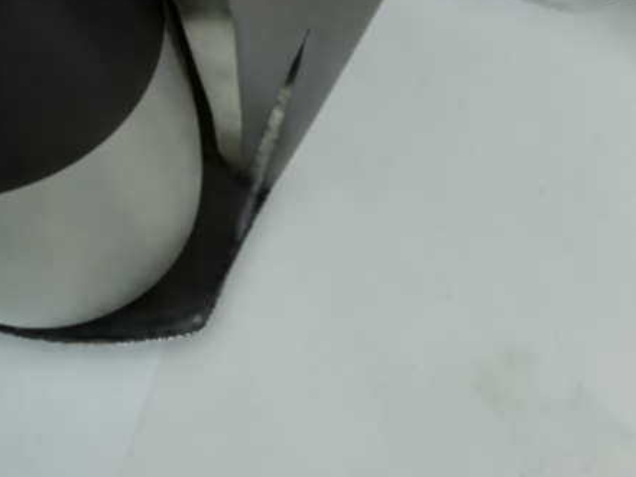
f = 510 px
nearest to cam (the surface at column 100, row 211|the surface at column 68, row 168): the surface at column 68, row 168
nearest to cam (the surface at column 327, row 474|the surface at column 142, row 62): the surface at column 142, row 62
nearest to cam (the surface at column 231, row 461|the surface at column 314, row 46): the surface at column 314, row 46
the surface at column 213, row 26 distance from lens: 13.8 centimeters
3D distance between the surface at column 213, row 26 and the surface at column 68, row 168: 5.5 centimeters
the surface at column 314, row 46 ↔ the surface at column 100, row 211 distance: 8.1 centimeters
est. distance the surface at column 327, row 474 to the surface at column 231, row 461: 4.9 centimeters
